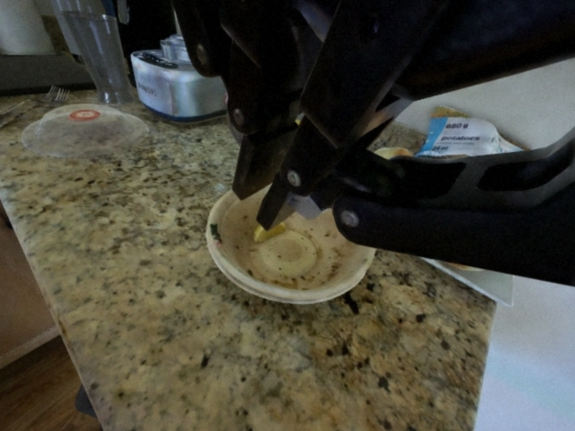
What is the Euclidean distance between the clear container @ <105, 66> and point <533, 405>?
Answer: 141.9 centimetres
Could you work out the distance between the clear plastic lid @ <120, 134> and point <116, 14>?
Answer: 47.9 centimetres
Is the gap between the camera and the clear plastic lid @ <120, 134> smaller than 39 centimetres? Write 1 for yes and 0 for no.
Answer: 0
